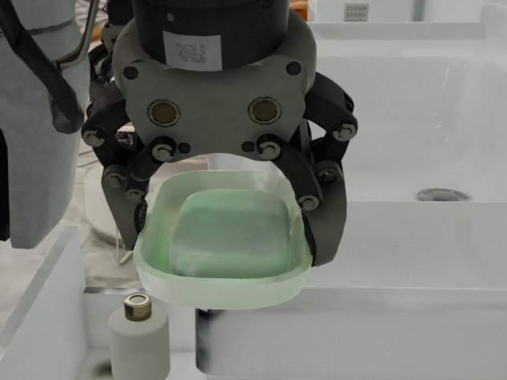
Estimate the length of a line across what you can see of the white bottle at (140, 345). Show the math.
True size ≈ 6.5 cm
Edges: (109, 348), (169, 344)
Size in pixels = √((169 − 109)² + (348 − 344)²) = 60 px
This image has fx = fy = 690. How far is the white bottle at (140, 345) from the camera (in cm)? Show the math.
Depth = focal length × true size / size in pixels = 690 × 6.5 / 60 = 74.8 cm
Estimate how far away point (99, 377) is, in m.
0.772
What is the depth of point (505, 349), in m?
0.368
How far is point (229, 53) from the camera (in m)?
0.236
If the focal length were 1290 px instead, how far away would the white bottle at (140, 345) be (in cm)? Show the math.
Depth = focal length × true size / size in pixels = 1290 × 6.5 / 60 = 139.8 cm
